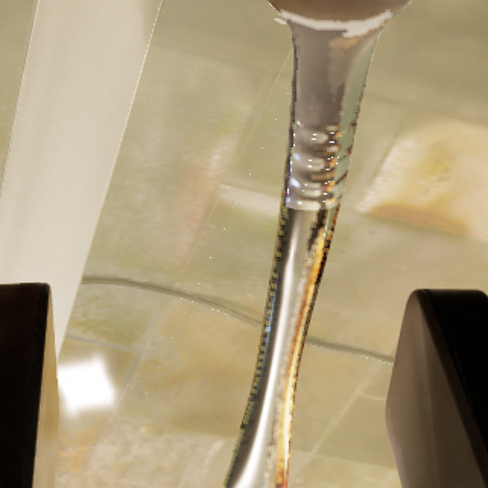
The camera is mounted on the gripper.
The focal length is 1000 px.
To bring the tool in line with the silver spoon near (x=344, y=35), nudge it right.
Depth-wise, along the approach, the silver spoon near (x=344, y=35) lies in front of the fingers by 1.1 centimetres.
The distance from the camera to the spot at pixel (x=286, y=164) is 10.5 centimetres.
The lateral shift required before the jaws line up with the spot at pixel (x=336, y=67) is 1.0 centimetres to the right.
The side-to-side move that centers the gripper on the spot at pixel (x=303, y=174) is 0.8 centimetres to the right.
